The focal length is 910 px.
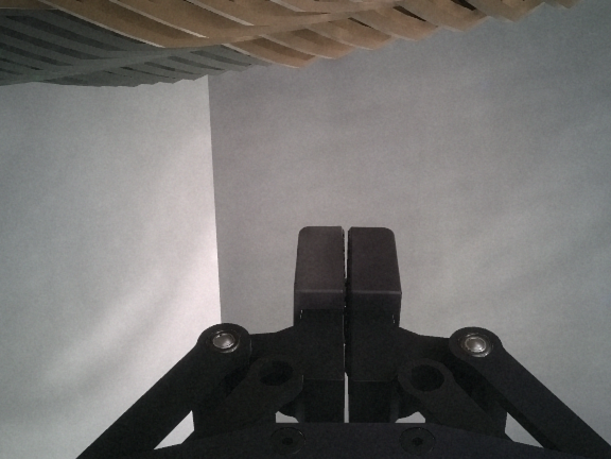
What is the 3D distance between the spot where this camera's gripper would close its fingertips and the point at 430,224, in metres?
0.334

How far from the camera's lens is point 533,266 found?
0.453 metres

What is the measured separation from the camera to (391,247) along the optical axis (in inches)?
5.80

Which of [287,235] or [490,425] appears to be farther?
[287,235]

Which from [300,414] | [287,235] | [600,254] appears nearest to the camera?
[300,414]

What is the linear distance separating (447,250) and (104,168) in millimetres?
195

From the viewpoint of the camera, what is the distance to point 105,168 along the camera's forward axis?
372 mm

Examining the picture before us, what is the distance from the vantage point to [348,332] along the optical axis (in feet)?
0.471

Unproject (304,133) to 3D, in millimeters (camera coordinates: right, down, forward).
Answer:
(0, -57, 537)

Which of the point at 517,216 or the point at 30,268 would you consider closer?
the point at 30,268

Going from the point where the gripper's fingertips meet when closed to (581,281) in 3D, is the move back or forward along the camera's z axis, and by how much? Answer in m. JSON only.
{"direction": "forward", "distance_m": 0.279}

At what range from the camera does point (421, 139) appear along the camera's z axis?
1.610 feet

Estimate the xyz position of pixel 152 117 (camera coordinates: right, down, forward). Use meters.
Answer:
(-0.067, -0.049, 0.397)

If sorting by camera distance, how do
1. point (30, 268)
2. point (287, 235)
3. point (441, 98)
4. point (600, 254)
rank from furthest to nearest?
point (287, 235)
point (441, 98)
point (600, 254)
point (30, 268)

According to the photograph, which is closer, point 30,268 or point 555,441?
point 555,441

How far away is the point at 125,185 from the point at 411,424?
28.4 cm

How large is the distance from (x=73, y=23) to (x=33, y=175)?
216 millimetres

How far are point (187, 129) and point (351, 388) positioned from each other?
11.78 inches

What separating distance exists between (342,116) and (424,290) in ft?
0.367

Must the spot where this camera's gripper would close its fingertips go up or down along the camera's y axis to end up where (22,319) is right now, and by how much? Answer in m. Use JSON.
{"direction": "down", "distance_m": 0.026}

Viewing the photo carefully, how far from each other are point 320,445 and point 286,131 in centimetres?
44.3

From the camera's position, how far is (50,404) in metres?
0.336

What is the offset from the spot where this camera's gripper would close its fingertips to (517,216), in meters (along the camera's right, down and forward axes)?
(0.101, -0.013, 0.299)

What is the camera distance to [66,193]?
0.354m

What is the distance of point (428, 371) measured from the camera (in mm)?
126

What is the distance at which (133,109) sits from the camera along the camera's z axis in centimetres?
38.9

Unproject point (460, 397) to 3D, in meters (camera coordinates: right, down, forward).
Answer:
(0.021, 0.022, 0.121)
